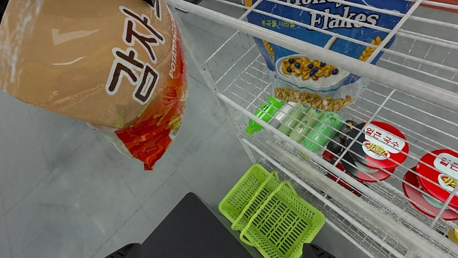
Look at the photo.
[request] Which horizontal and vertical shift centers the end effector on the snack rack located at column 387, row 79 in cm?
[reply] Right 13.5 cm, up 7.4 cm.
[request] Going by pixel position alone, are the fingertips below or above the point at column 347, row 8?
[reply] Below.
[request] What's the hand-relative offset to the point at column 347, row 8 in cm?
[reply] Right 17.9 cm, up 14.4 cm, forward 25.9 cm.
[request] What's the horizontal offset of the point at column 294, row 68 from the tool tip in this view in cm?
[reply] Right 13.3 cm.
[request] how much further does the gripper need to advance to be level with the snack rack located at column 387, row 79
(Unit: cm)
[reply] 7.3 cm.
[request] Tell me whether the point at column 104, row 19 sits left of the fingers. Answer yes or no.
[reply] Yes.
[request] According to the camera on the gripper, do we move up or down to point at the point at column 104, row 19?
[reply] Up.
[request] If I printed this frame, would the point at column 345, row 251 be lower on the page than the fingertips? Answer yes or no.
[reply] Yes.
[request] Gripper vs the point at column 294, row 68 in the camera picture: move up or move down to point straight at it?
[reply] Up.
